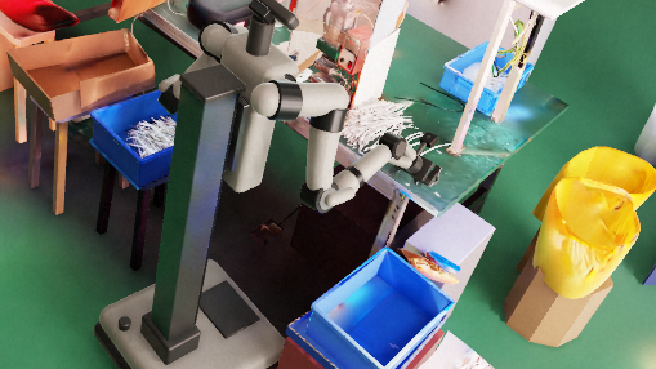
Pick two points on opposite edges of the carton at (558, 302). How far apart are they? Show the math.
True span: about 32.2 cm
Opposite edges: (517, 278), (588, 320)
Apparent span = sqrt((588 - 517)^2 + (320 - 278)^2) = 82 px
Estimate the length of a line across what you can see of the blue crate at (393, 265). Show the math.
True span: about 30.6 cm
Opposite edges: (341, 280), (413, 349)
Apparent span = sqrt((413 - 341)^2 + (349 - 280)^2) = 100 px
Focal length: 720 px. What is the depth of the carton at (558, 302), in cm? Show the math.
Depth = focal length * true span / apparent span = 720 * 32.2 / 82 = 282.7 cm
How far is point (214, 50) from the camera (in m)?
1.871
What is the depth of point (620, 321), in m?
3.127
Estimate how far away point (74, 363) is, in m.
2.431
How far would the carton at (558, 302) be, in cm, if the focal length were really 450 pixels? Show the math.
Depth = focal length * true span / apparent span = 450 * 32.2 / 82 = 176.7 cm
